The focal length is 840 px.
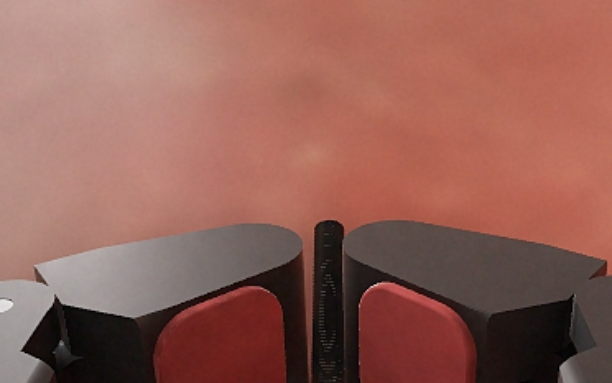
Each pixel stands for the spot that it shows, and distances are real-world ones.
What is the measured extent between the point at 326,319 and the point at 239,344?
0.042 m

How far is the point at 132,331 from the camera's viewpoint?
163 mm

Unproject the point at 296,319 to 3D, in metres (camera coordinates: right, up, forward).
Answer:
(-0.002, -0.029, 0.188)

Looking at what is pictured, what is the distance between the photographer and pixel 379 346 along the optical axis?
179mm

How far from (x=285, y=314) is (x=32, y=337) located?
0.054 metres

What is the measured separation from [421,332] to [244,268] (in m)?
0.040

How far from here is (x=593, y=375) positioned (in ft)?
0.441

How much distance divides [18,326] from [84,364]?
1.9 centimetres

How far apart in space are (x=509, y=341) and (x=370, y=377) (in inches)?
1.43

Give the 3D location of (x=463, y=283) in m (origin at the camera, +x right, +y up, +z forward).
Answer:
(0.032, -0.019, 0.169)

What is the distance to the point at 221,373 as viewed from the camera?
174 mm

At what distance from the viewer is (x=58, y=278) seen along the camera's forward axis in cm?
17.8

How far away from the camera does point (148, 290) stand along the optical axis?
0.563ft

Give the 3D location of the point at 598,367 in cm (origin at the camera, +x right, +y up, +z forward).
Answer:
(4.9, -2.9, 13.6)

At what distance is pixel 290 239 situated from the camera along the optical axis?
0.627ft

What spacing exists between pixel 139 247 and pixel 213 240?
0.016 metres

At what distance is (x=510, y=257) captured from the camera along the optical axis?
0.586 feet

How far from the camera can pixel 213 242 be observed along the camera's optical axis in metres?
0.191
